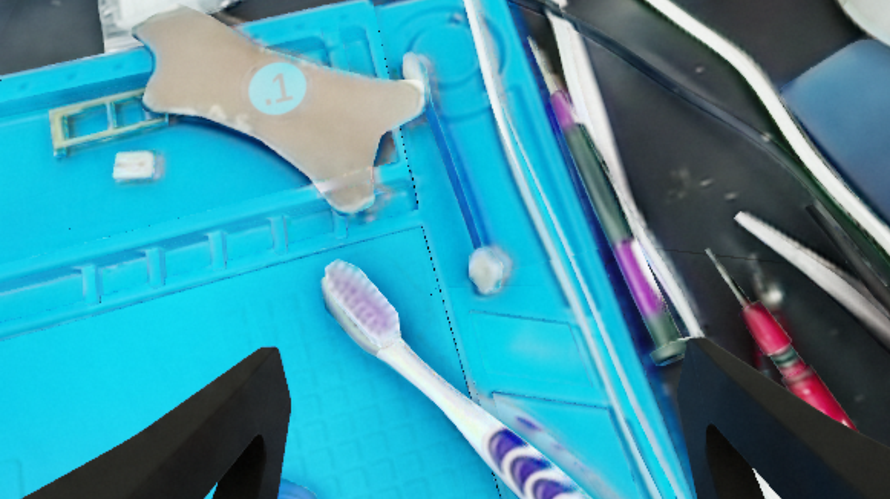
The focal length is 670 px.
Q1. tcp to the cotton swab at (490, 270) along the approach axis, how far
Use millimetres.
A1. 74

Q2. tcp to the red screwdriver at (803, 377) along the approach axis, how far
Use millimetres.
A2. 50

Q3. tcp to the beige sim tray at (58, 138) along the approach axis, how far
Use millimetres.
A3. 114

